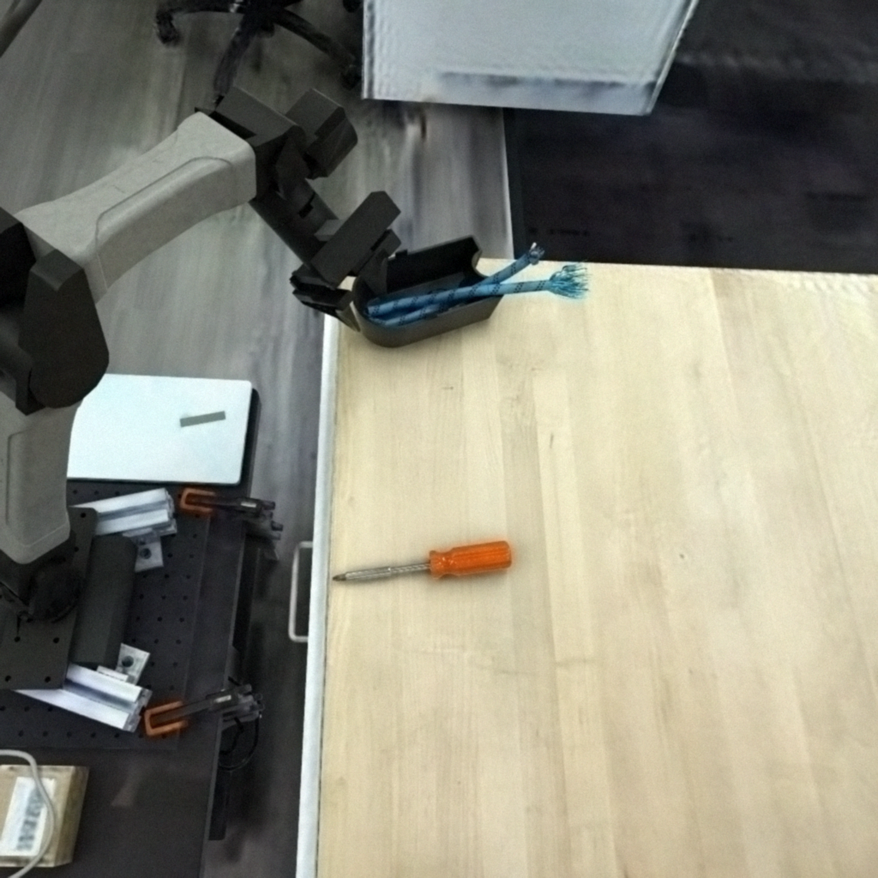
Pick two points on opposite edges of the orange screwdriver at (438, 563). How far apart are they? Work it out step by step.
Actual span ~ 18.9 cm
Opposite edges: (332, 579), (510, 553)
Span in pixels = sqrt((510 - 332)**2 + (579 - 553)**2) = 180 px
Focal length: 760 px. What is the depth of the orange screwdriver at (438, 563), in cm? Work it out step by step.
Distance = focal length * actual span / span in pixels = 760 * 18.9 / 180 = 79.8 cm
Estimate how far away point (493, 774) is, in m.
0.736
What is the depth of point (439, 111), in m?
2.261
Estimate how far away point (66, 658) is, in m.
0.802
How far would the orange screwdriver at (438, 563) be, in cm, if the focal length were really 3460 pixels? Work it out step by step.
Distance = focal length * actual span / span in pixels = 3460 * 18.9 / 180 = 363.3 cm
